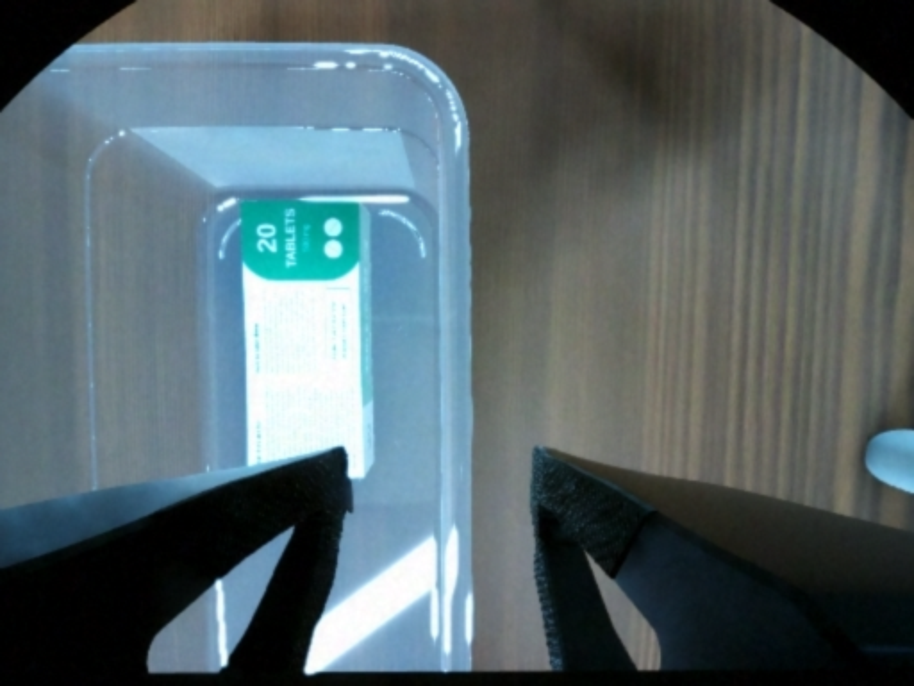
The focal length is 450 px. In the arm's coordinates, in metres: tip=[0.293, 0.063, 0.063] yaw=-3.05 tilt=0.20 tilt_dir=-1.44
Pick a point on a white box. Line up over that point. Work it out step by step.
White box: pixel (288, 334)
Where the gripper would land: (443, 451)
Error right in the picture ≈ -0.070 m
Error up in the picture ≈ 0.029 m
Picture right, in the arm's axes = (cos(yaw), sin(yaw)) = (cos(-3.05), sin(-3.05)) = (-0.996, -0.091)
Picture up, in the arm's axes = (-sin(yaw), cos(yaw)) = (0.091, -0.996)
Move = error right × picture right + error up × picture up = -0.070 × (-0.996, -0.091) + 0.029 × (0.091, -0.996) = (0.072, -0.023) m
New position = tip + move = (0.293, 0.063) + (0.072, -0.023) = (0.365, 0.040) m
Distance to move = √(0.072² + (-0.023)²) = 0.076 m
Lined up to begin with (within 0.02 m)? 0.076 ≥ 0.02, so no
